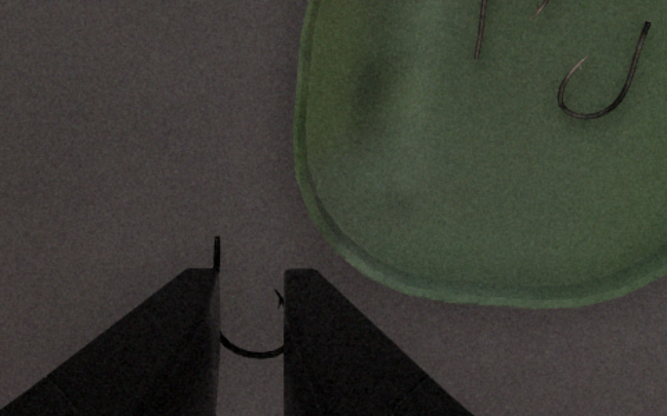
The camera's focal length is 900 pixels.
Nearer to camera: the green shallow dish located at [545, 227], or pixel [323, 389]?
Pixel [323, 389].
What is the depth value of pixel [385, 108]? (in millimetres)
Approximately 132 millimeters.
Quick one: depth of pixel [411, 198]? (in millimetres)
Approximately 138 millimeters.
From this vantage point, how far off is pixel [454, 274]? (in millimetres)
Approximately 144 millimeters.
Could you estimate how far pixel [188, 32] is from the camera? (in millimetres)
Approximately 129 millimeters.
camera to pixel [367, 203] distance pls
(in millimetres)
Approximately 138 millimeters.
